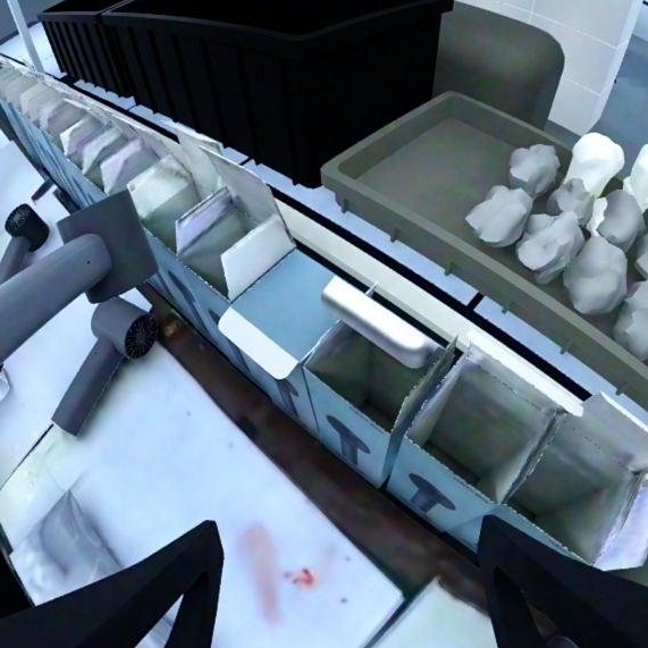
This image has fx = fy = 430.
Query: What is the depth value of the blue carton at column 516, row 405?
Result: 25.2 cm
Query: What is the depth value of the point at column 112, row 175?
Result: 37.5 cm
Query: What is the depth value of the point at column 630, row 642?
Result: 3.6 cm
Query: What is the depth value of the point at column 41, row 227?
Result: 57.5 cm
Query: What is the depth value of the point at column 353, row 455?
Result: 34.8 cm
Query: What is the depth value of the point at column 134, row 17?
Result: 56.0 cm
